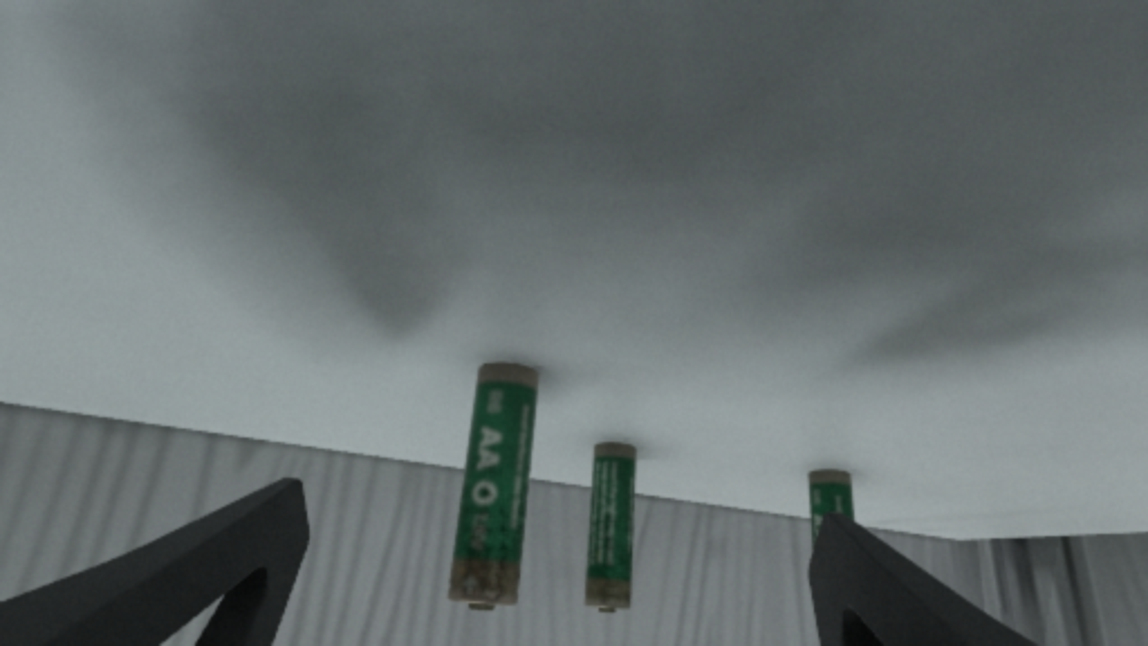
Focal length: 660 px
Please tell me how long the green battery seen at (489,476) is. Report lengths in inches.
1.9 inches.
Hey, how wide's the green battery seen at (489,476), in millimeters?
14 millimeters.
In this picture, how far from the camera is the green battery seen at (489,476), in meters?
0.133 meters.
